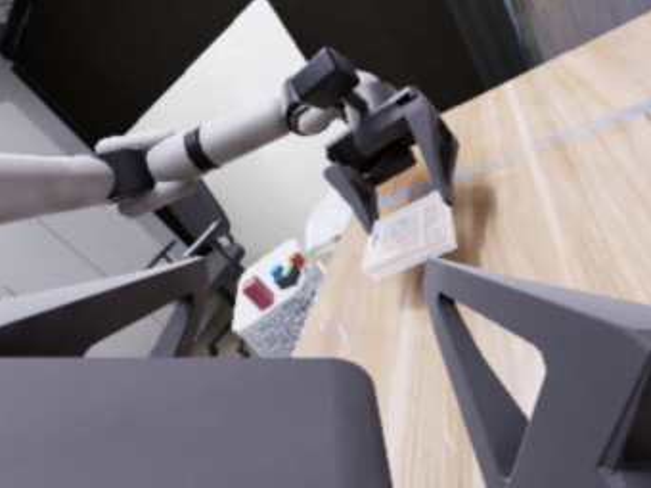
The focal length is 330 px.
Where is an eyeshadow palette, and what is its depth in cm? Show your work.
Position in the image: (403, 242)
Edge pixels: (361, 261), (451, 216)
Span in the image = √((451 - 361)² + (261 - 216)²) = 101 px
Real span ≈ 7.4 cm
Depth = focal length · real span / span in the image = 330 · 7.4 / 101 = 24.2 cm
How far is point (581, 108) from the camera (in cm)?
32.2
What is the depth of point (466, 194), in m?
0.323
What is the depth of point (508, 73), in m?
1.431
